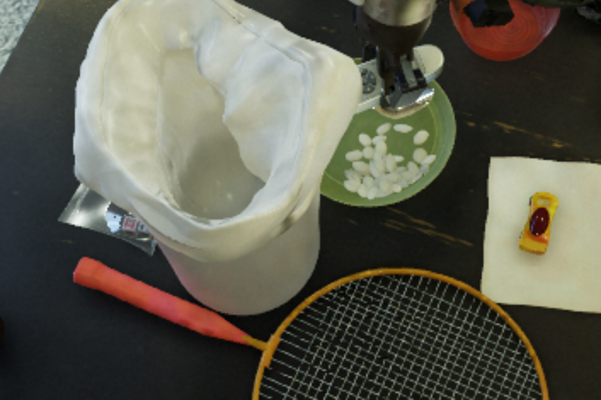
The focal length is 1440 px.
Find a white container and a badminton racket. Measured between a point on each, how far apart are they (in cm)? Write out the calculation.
White container: pixel (208, 70), depth ≈ 131.3 cm
Badminton racket: pixel (164, 302), depth ≈ 153.1 cm
Offset across the image ≈ 24.1 cm
Depth offset = 153.1 − 131.3 = 21.8 cm
Total distance = √(offset across the image² + depth offset²) = √(24.1² + 21.8²) = 32.5 cm
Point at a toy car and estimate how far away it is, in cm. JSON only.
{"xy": [540, 220], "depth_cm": 150.8}
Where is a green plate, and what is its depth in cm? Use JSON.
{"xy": [441, 126], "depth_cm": 159.7}
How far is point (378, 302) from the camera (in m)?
1.52
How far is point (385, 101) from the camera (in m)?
1.53
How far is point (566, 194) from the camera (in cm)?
153.6
